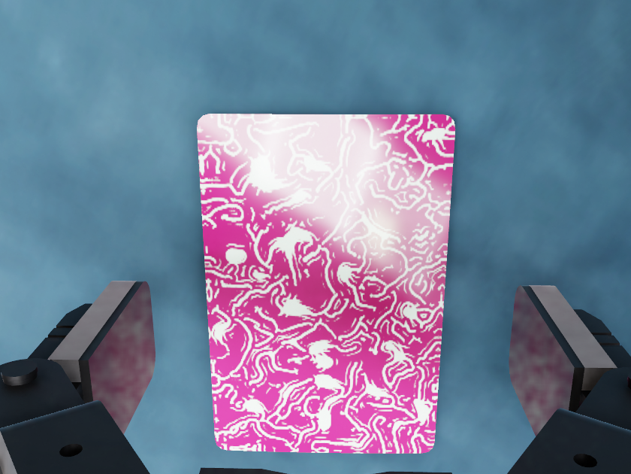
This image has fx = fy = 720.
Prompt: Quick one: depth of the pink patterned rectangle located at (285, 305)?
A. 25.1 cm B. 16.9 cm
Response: B.

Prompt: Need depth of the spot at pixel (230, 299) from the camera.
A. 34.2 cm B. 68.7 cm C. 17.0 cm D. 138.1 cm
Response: C.

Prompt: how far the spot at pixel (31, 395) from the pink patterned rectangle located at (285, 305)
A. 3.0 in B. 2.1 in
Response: A.

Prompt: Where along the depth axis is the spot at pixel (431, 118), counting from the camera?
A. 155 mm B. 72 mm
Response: A.

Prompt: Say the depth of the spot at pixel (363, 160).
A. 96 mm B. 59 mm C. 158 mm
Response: C.

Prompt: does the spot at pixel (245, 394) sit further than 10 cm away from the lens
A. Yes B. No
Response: A.

